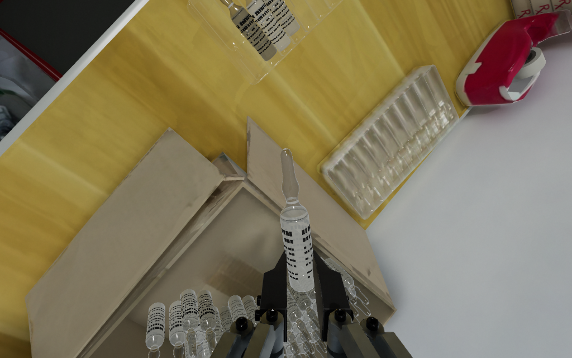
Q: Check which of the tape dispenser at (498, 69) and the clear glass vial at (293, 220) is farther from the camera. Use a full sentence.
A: Of the tape dispenser at (498, 69) and the clear glass vial at (293, 220), the camera is farther from the tape dispenser.
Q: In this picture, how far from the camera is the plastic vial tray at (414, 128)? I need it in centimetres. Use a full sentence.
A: The camera sees the plastic vial tray at (414, 128) at a depth of 38.9 cm.
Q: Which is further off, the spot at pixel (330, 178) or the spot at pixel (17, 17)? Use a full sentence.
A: Of the spot at pixel (330, 178) and the spot at pixel (17, 17), the camera is farther from the spot at pixel (17, 17).
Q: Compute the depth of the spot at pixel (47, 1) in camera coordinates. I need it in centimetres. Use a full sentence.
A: The distance from the camera to the spot at pixel (47, 1) is 61.1 cm.
